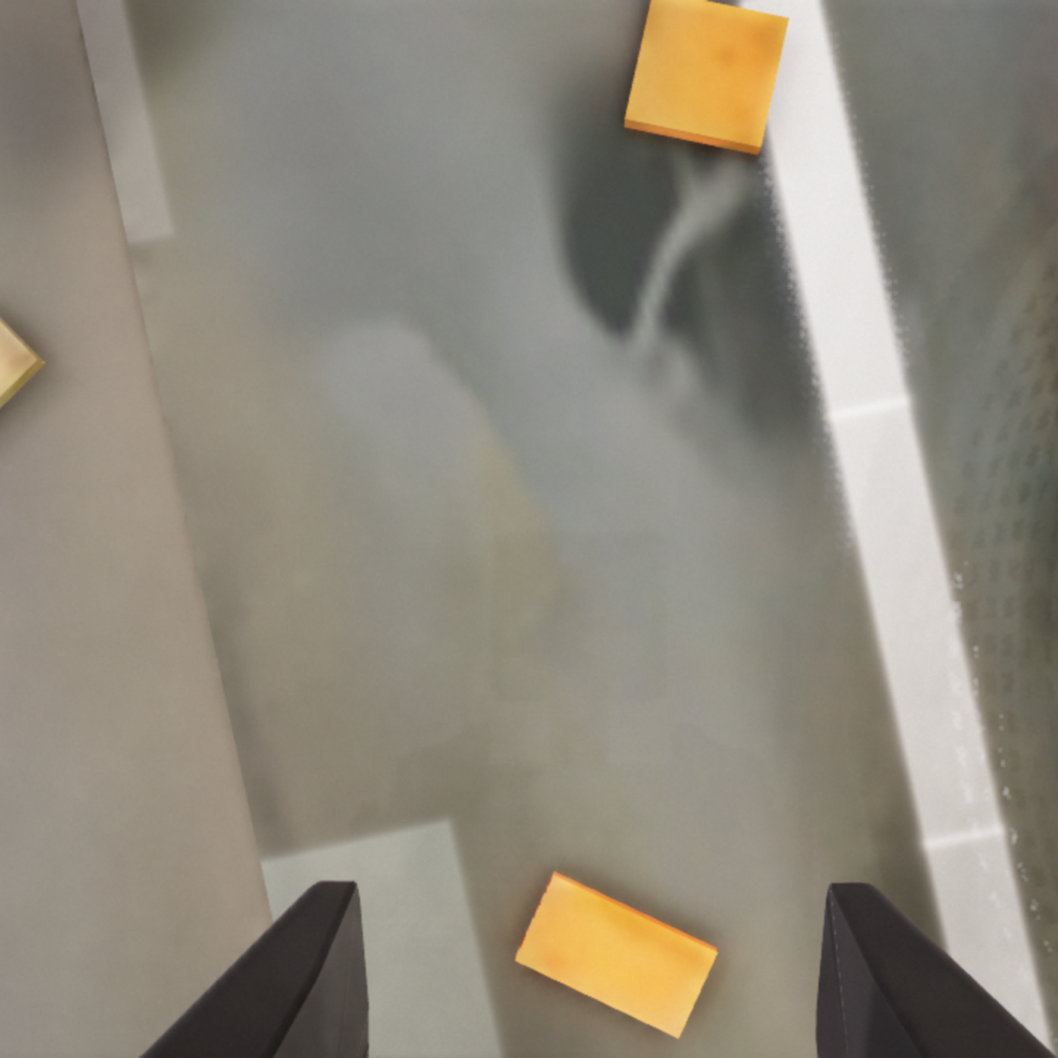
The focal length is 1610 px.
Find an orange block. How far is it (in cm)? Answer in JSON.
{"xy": [691, 44], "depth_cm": 19.2}
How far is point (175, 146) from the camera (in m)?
0.197
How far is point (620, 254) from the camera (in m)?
0.194
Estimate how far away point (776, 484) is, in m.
0.192
